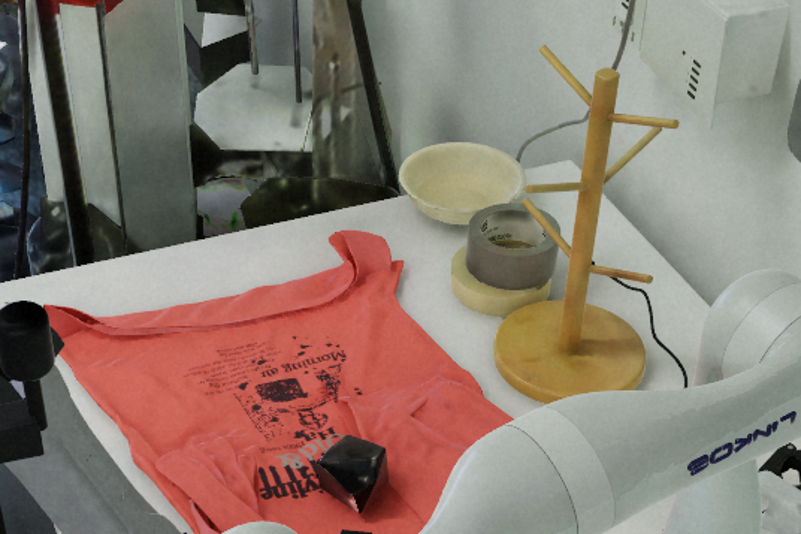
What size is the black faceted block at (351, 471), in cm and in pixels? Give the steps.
Real size ≈ 6.5 cm
Edges: (331, 496), (375, 444)
Size in pixels = √((375 - 331)² + (496 - 444)²) = 68 px
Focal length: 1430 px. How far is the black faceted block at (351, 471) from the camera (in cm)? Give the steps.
Distance = focal length × real size / size in pixels = 1430 × 6.5 / 68 = 136.7 cm
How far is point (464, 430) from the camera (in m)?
1.431
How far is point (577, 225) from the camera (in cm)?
142.6
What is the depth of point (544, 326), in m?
1.560
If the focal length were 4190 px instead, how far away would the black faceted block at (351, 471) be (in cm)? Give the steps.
Distance = focal length × real size / size in pixels = 4190 × 6.5 / 68 = 400.5 cm
